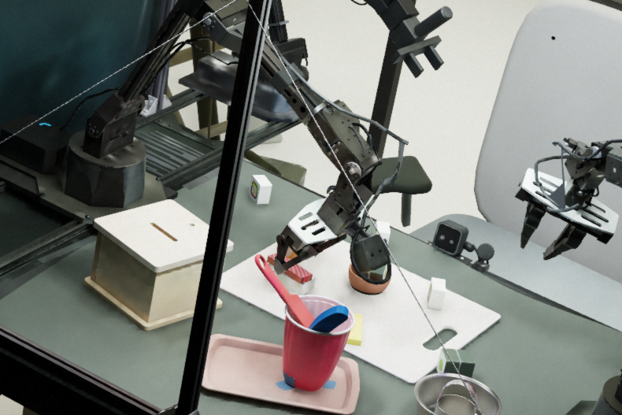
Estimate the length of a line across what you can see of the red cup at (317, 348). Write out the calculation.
Physical size ≈ 8.2 cm
Opposite edges: (283, 344), (342, 351)
Size in the image = √((342 − 283)² + (351 − 344)²) = 59 px
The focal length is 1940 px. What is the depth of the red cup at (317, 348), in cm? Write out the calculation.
Depth = focal length × physical size / size in the image = 1940 × 8.2 / 59 = 269.6 cm
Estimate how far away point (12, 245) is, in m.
2.937
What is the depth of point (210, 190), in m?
3.200
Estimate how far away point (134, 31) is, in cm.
329.6
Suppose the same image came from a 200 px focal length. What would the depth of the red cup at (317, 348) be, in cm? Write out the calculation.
Depth = focal length × physical size / size in the image = 200 × 8.2 / 59 = 27.8 cm
